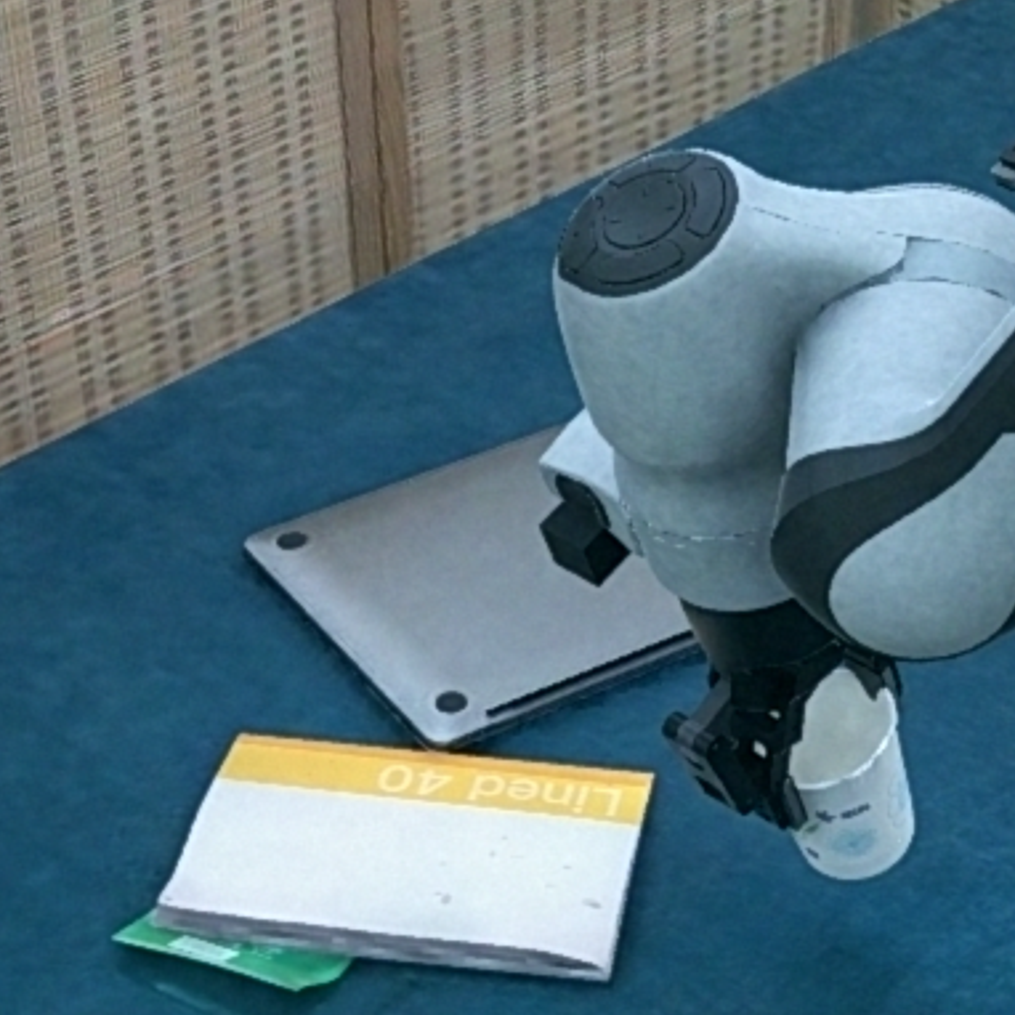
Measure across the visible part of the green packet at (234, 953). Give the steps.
Actual size ≈ 10.0 cm
Opposite edges: (125, 929), (337, 976)
Size in pixels = √((337 - 125)² + (976 - 929)²) = 217 px
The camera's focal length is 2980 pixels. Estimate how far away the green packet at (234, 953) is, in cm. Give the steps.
Distance = focal length · actual size / size in pixels = 2980 · 10.0 / 217 = 137.3 cm
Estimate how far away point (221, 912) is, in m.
1.357
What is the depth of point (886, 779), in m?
1.302
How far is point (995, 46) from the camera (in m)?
2.143
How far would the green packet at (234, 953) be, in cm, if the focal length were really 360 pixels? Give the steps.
Distance = focal length · actual size / size in pixels = 360 · 10.0 / 217 = 16.6 cm
